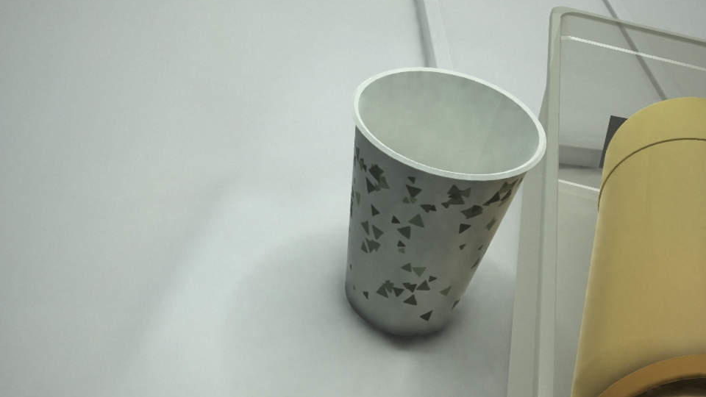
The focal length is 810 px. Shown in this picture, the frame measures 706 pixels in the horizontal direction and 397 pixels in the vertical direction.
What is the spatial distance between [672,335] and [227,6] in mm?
461

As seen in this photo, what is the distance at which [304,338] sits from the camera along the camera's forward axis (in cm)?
39.2

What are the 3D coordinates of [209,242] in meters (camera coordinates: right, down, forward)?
(-0.077, 0.023, 0.435)

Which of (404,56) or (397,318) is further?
(404,56)

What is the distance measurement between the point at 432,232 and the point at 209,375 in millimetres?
120

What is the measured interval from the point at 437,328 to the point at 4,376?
7.96 inches

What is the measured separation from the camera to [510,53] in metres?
0.644

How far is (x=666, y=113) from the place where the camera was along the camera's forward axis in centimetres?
44.5

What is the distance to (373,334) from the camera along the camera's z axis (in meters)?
0.401

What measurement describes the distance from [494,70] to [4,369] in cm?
40.8

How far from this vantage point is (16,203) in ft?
1.426

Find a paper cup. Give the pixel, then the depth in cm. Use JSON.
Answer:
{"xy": [481, 145], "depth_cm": 40.0}

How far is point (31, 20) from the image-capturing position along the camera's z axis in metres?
0.588

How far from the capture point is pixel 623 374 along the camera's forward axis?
309mm

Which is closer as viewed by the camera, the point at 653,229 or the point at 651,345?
the point at 651,345

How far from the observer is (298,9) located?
2.194 ft

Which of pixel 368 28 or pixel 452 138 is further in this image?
pixel 368 28

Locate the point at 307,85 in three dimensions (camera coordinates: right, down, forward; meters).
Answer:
(-0.033, -0.080, 0.577)
